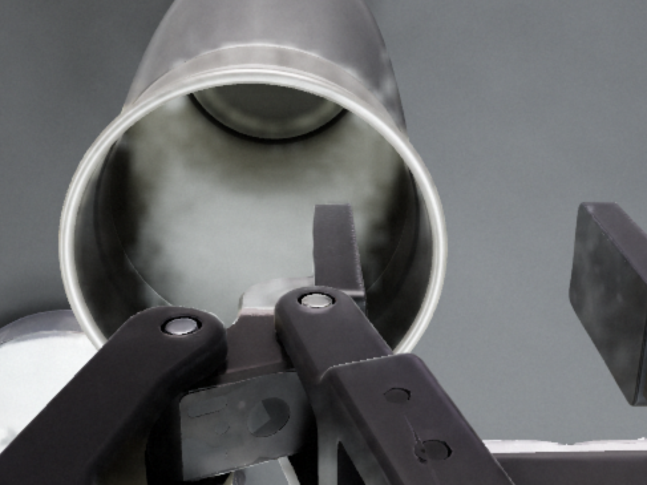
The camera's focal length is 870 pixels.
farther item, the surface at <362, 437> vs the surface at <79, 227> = The surface at <79, 227>.
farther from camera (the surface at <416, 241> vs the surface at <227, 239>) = The surface at <227, 239>.
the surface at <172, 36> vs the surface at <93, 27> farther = The surface at <93, 27>.
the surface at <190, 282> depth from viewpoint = 25.4 cm.
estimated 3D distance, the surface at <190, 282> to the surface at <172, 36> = 7.0 cm.
